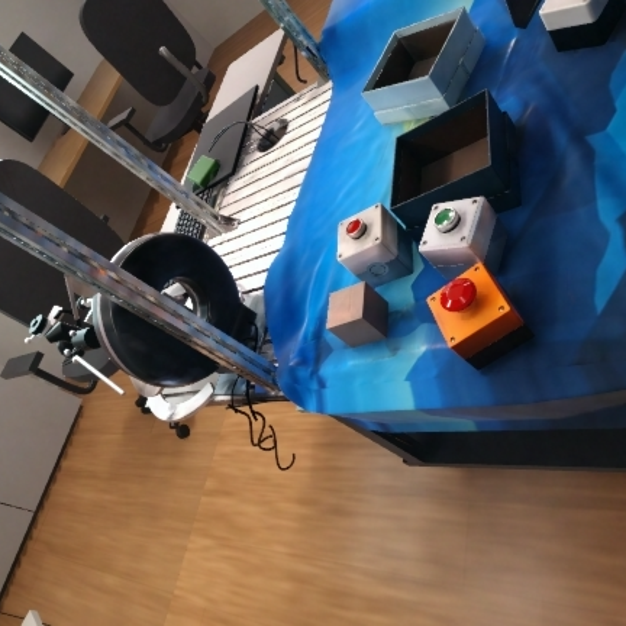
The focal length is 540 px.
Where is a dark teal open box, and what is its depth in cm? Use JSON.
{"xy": [451, 152], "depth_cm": 80.4}
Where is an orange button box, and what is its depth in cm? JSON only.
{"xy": [468, 315], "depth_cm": 56.8}
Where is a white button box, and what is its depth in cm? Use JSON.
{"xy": [445, 247], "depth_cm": 62.8}
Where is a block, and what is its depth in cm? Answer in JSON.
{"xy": [351, 305], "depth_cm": 70.6}
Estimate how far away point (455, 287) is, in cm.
56.5
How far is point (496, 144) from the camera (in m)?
0.672
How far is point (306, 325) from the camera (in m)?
0.823
